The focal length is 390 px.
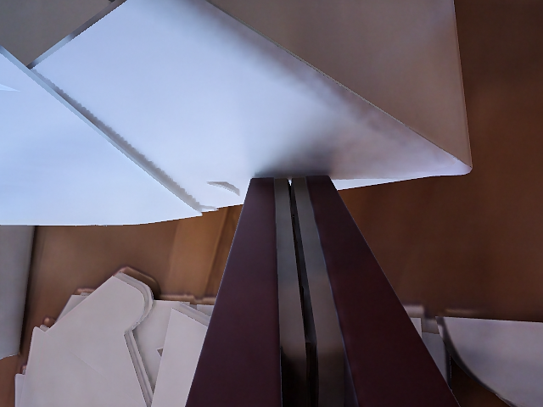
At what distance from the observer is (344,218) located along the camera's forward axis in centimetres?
4.7

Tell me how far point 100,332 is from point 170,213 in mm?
200

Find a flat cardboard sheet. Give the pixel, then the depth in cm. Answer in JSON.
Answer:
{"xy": [137, 367], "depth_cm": 23.5}

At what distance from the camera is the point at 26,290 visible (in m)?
0.323

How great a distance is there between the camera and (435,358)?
15.1cm

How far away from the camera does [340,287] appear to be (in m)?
0.035

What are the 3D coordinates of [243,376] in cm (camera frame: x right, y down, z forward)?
(-0.2, 1.2, 2.6)

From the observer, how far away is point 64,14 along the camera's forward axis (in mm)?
137

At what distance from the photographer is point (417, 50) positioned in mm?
47

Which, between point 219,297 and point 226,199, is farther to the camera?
point 226,199

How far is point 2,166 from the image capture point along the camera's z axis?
1.67 inches

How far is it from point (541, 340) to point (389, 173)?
11.4 cm

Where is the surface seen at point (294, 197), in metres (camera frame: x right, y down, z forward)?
(0.003, -0.001, 0.056)

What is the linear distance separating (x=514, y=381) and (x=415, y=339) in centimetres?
14.0

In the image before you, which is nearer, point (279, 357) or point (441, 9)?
point (279, 357)

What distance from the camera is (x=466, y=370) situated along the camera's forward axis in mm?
143

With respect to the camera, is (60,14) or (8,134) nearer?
(8,134)
